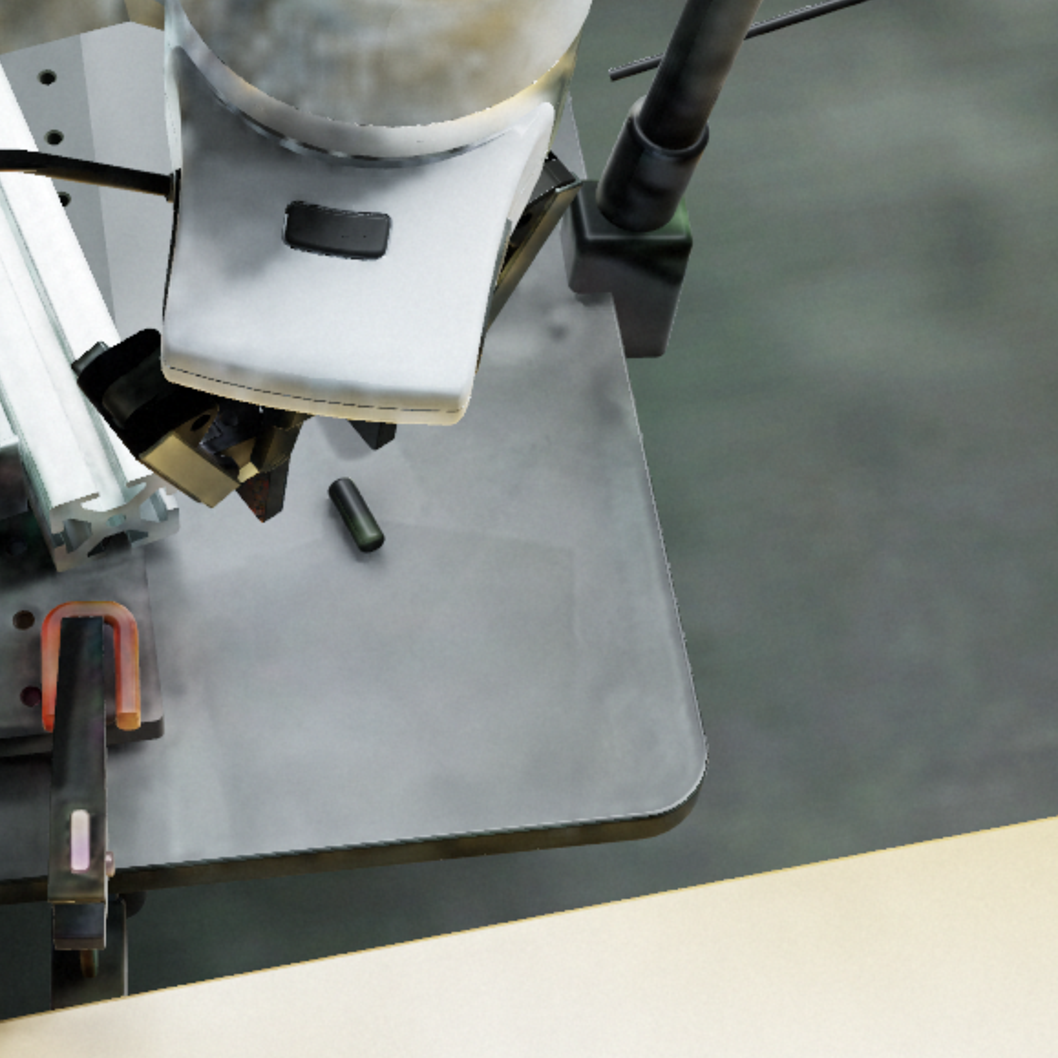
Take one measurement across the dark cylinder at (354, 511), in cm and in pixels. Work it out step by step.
True size ~ 2.5 cm
Edges: (336, 479), (375, 549)
Size in the image = sqrt((375 - 336)**2 + (549 - 479)**2) = 80 px
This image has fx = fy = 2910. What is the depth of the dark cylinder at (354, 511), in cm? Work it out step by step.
Distance from the camera = focal length * true size / size in the image = 2910 * 2.5 / 80 = 90.9 cm
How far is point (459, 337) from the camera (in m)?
0.582
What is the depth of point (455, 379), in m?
0.581
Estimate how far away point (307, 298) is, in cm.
58.3
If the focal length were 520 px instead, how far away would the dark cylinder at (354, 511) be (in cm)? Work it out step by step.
Distance from the camera = focal length * true size / size in the image = 520 * 2.5 / 80 = 16.2 cm
